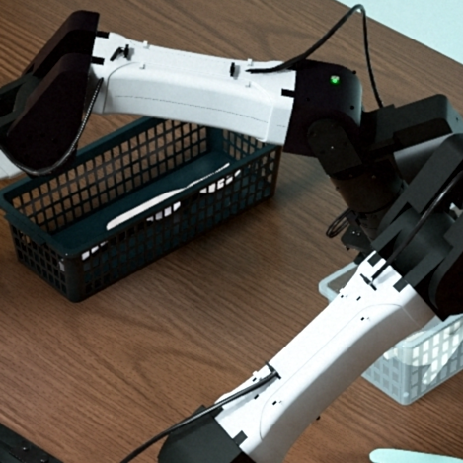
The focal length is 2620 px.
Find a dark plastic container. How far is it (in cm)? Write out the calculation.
Position in the image: (165, 235)
Edge pixels: (113, 132), (173, 250)
Size in pixels = sqrt((173 - 113)**2 + (250 - 132)**2) = 132 px
Actual size ~ 13.8 cm
Depth = focal length * actual size / size in pixels = 2620 * 13.8 / 132 = 273.9 cm
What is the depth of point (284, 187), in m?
2.73
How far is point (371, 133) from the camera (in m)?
2.33
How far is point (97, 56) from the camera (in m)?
2.28
